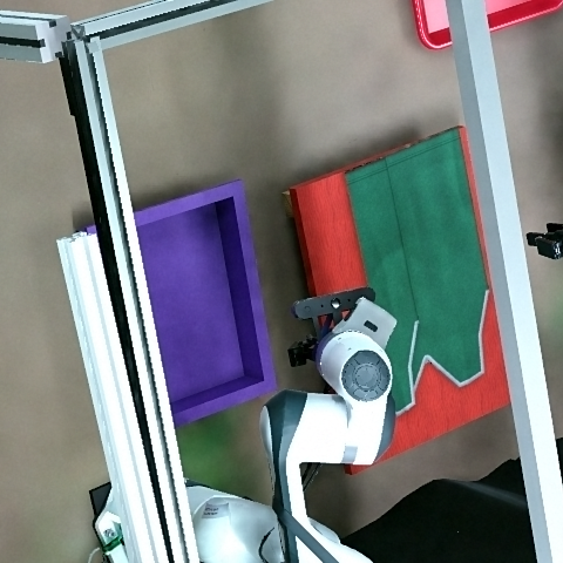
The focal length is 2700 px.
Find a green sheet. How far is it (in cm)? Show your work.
Location: (409, 259)
Opposite edges: (401, 149), (449, 379)
Apparent size = √((449 − 401)² + (379 − 149)²) = 235 px
Actual size ≈ 40.9 cm
Depth = focal length × actual size / apparent size = 2700 × 40.9 / 235 = 469.9 cm
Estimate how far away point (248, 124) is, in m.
4.329
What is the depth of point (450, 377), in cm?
455.9
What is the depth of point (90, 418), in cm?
420.6
